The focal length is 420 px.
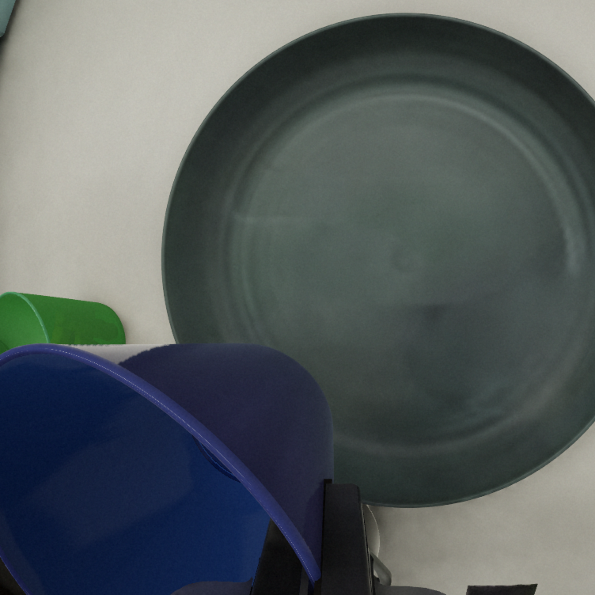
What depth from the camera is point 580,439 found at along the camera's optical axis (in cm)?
19.0

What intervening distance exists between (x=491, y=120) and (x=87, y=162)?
0.278m

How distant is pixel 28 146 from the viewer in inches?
11.88

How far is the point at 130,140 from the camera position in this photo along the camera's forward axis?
0.865ft

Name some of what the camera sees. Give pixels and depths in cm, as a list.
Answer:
- grey plate (422, 178): 20.1 cm

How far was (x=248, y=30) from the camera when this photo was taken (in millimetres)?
230

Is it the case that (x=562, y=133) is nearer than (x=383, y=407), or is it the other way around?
(x=562, y=133)

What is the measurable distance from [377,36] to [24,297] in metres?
0.237

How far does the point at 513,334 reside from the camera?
0.194 metres

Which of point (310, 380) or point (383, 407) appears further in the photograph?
point (383, 407)

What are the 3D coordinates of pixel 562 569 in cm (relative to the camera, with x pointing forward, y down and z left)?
(19.6, 18.7, -17.3)

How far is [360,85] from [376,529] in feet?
0.837

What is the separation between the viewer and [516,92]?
0.571 feet

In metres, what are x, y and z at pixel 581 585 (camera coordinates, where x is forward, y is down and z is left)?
(0.192, 0.207, -0.192)

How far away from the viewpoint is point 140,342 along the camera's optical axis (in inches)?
10.77

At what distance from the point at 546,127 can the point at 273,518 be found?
21.5cm

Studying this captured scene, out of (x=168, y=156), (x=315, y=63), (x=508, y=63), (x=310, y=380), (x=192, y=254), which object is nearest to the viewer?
(x=310, y=380)

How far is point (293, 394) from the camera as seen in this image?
8.9 cm
